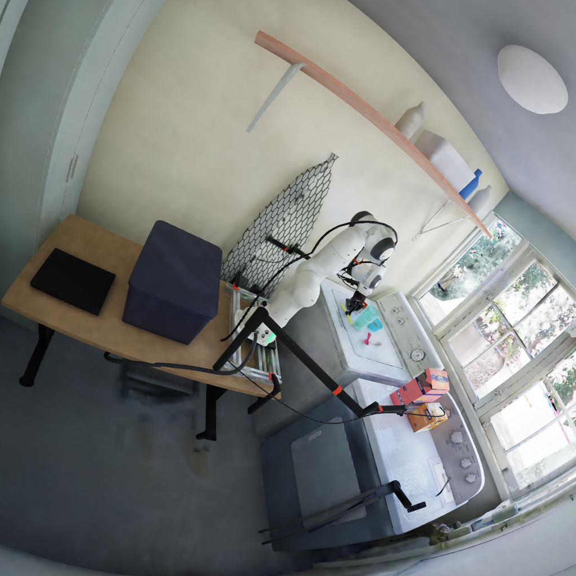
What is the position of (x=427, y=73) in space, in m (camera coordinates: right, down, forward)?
(0.716, -1.100, 1.089)

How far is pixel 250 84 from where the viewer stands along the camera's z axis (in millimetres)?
1088

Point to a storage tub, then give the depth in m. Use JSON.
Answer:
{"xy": [172, 299], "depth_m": 0.909}

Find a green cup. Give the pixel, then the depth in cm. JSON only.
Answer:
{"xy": [369, 316], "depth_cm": 153.1}

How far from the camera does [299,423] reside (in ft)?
4.85

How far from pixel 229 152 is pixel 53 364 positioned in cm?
150.8

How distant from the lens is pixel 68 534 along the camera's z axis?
695mm

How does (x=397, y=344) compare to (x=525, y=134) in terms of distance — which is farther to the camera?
(x=397, y=344)

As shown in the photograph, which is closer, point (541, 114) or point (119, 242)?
point (541, 114)

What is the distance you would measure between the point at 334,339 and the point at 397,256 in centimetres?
81.0

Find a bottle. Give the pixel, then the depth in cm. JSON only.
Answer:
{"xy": [411, 121], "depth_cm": 113.1}

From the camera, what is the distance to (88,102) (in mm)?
788

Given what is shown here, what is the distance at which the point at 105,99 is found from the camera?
0.92 m

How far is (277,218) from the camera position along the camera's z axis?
1510 millimetres

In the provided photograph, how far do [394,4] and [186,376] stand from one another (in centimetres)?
162.2

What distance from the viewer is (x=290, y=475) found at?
1352mm

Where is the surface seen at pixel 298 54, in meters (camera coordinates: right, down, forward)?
(0.037, -0.836, 0.812)

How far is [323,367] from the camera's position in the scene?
1.46 m

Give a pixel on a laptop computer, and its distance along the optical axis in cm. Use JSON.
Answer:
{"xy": [56, 282], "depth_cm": 82.8}

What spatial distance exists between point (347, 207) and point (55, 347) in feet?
6.25

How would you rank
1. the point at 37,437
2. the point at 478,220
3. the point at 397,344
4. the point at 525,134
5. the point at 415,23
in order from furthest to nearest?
1. the point at 397,344
2. the point at 478,220
3. the point at 37,437
4. the point at 525,134
5. the point at 415,23
